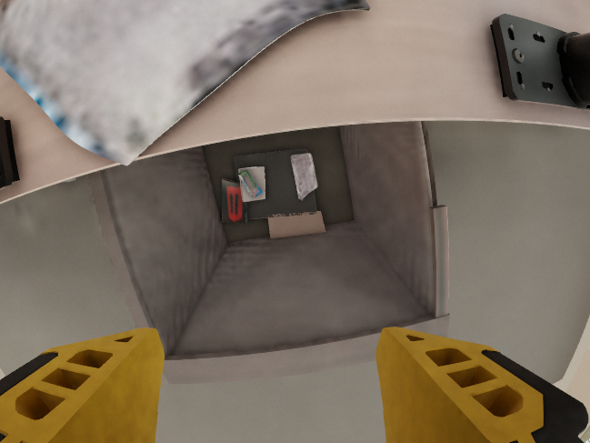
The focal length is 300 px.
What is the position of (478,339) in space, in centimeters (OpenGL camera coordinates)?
(90.1, -55.5, -116.3)

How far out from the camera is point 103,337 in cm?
6.9

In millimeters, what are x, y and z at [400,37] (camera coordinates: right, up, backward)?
(78, 133, -177)

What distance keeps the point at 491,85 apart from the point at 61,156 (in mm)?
361

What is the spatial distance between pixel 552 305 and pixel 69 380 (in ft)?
6.125

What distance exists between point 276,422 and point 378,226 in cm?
121.7

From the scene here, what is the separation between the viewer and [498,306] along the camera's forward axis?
1115 mm

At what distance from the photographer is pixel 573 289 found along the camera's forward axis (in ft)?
3.671

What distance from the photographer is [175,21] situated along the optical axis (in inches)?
6.23

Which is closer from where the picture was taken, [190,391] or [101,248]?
[101,248]

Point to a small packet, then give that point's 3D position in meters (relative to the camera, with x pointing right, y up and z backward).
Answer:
(305, 176), at (0.028, 0.123, -0.796)

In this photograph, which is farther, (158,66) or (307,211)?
(307,211)

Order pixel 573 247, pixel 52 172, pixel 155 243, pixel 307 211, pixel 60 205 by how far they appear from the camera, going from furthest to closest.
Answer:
1. pixel 573 247
2. pixel 60 205
3. pixel 307 211
4. pixel 155 243
5. pixel 52 172

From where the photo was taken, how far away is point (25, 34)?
127 mm

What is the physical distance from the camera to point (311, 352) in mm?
463

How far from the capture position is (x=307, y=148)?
832 millimetres

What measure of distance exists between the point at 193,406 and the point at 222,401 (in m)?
0.179

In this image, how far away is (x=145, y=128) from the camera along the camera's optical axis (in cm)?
18.0
